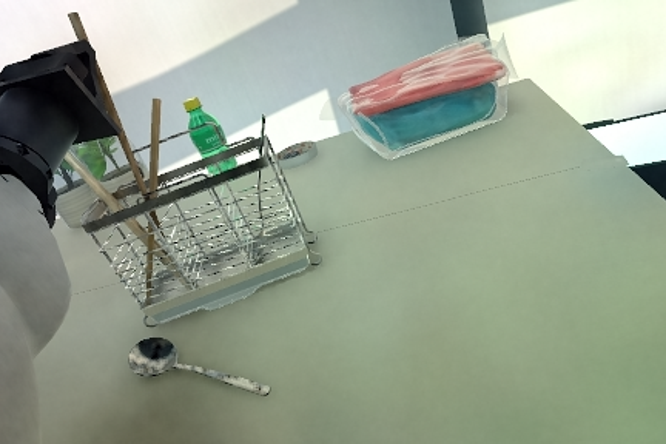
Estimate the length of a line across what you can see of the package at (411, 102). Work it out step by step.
Actual span ≈ 25.8 cm
Edge pixels: (351, 125), (513, 66)
Apparent span = √((513 - 351)² + (125 - 66)²) = 172 px
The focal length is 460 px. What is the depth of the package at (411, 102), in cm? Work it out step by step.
Depth = focal length × actual span / apparent span = 460 × 25.8 / 172 = 69.0 cm
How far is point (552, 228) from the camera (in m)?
0.454
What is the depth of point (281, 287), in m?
0.524
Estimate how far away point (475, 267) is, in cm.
44.2
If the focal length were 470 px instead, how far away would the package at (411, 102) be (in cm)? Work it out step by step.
Depth = focal length × actual span / apparent span = 470 × 25.8 / 172 = 70.5 cm
